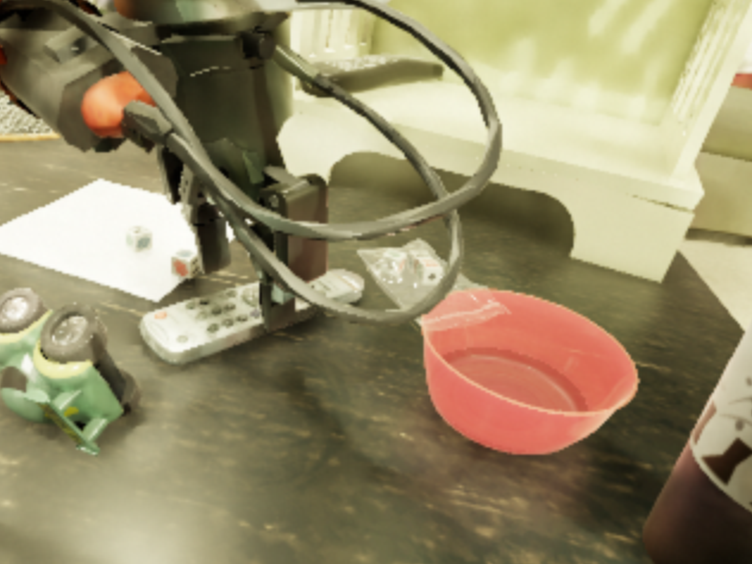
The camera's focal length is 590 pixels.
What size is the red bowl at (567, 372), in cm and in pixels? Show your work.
Physical span ≈ 11.5 cm
Edge pixels: (426, 371), (637, 371)
Span in the image = 637 - 426 = 211 px
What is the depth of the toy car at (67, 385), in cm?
29.5
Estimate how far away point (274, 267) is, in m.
0.16
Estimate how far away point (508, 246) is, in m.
0.56
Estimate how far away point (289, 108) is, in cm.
29.8
